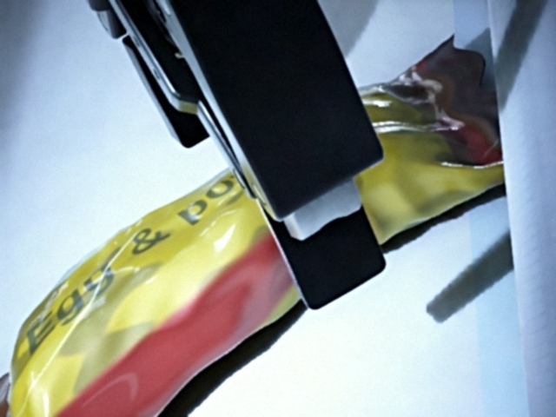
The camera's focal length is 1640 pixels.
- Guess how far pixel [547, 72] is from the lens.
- 32.8 centimetres
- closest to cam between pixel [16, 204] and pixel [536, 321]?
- Pixel [536, 321]
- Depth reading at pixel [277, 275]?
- 42.6 centimetres
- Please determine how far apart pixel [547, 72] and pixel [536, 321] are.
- 5.7 centimetres
